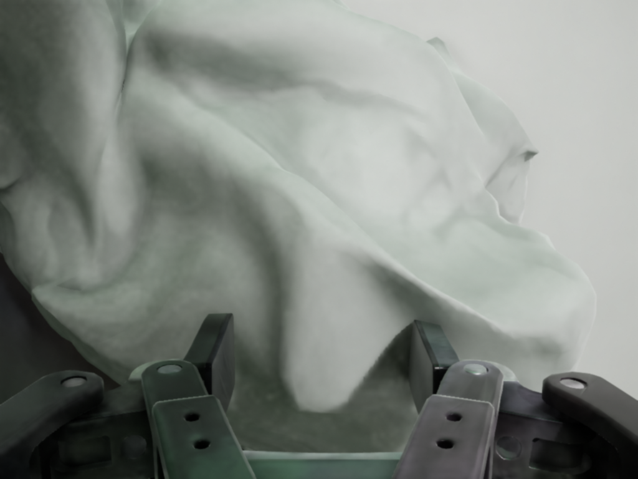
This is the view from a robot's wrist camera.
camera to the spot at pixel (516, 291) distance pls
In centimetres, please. Approx. 18.1 cm.
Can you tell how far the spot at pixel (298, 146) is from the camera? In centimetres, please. Approx. 22.5 cm.
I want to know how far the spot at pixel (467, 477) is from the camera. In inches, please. Approx. 3.7 in.
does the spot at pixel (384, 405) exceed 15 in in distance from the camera No.
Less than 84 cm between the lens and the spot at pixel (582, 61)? Yes.
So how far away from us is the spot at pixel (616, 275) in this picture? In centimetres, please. Approx. 42.8 cm.
